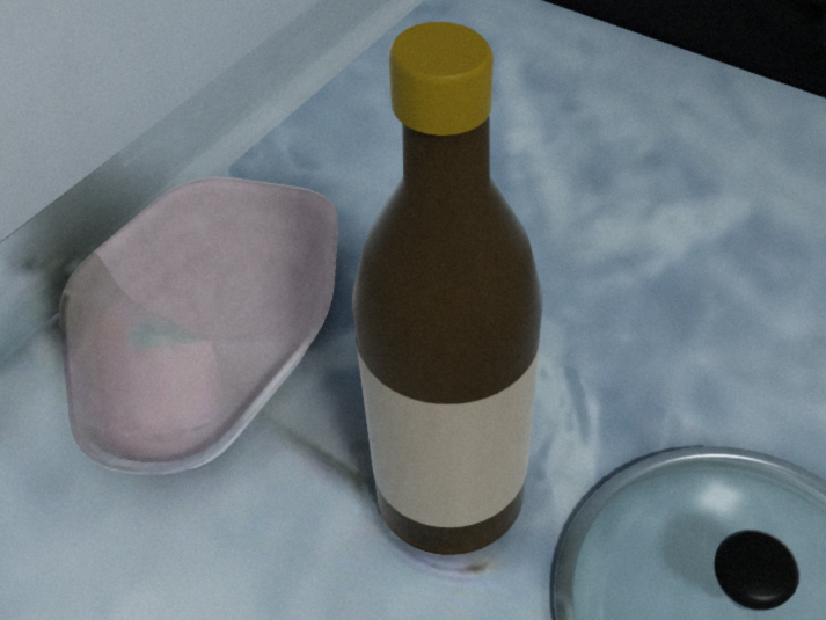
The width of the dark sauce bottle at pixel (470, 348) is 2.6 in.
In camera coordinates, the pink dish at pixel (195, 366) has a depth of 19.6 in.
In this image, the depth of the glass pot lid at pixel (740, 571) is roughly 15.7 in.
